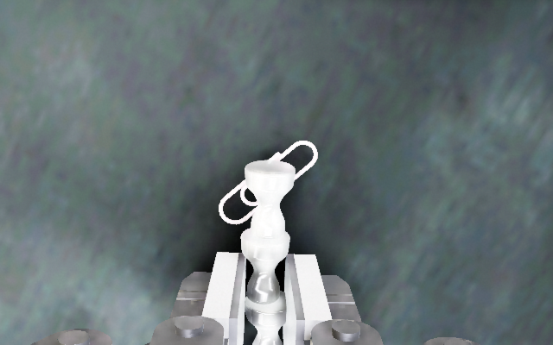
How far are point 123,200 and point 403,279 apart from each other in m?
0.070

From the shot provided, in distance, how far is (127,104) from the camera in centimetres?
15.1

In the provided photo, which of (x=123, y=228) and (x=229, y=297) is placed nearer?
(x=229, y=297)

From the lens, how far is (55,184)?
155 millimetres

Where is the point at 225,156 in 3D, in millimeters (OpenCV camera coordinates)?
(-12, -4, 154)

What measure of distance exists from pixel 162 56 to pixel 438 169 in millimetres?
69

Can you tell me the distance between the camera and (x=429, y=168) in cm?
15.6

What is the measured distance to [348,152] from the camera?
154 millimetres

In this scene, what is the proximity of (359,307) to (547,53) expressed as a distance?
74mm

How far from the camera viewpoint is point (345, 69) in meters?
0.150

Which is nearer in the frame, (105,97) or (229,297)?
(229,297)

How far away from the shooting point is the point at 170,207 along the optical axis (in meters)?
0.157

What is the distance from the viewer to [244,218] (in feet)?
0.508

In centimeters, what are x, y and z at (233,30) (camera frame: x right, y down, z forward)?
(-0.9, -3.2, 14.7)

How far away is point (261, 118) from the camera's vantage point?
0.499 ft

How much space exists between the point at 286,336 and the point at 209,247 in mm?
29

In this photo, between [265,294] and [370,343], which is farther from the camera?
[265,294]
